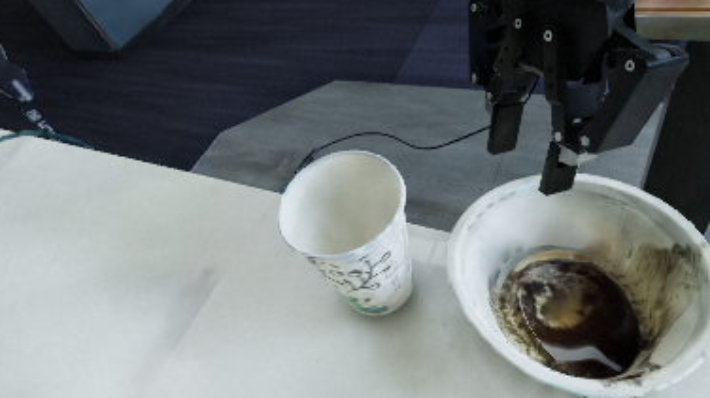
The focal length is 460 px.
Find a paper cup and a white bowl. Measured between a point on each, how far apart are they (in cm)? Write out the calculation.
Paper cup: pixel (357, 187), depth ≈ 35.5 cm
White bowl: pixel (624, 297), depth ≈ 31.8 cm
Gap across the image ≈ 19.5 cm
Depth gap = 35.5 − 31.8 = 3.7 cm
Distance = √(gap across the image² + depth gap²) = √(19.5² + 3.7²) = 19.8 cm
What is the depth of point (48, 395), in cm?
41.0
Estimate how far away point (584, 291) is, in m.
0.329
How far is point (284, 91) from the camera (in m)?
2.164
